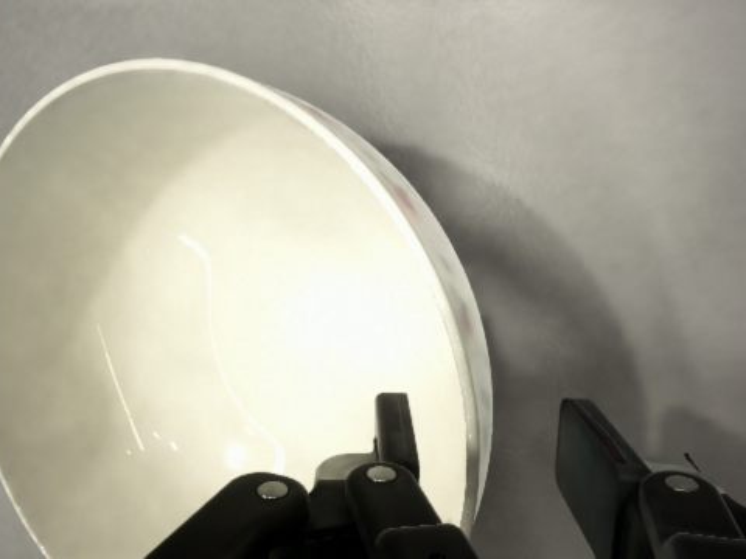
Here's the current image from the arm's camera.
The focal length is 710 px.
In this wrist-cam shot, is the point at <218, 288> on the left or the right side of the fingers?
left
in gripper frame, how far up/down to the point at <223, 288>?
0.010 m up
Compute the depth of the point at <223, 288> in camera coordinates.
0.260 m
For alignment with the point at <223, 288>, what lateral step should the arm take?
0.078 m left
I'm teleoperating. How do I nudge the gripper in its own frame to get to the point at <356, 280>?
0.029 m left / 0.020 m up / 0.069 m forward
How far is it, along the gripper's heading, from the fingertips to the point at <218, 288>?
0.095 m
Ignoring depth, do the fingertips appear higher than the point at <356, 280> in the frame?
no
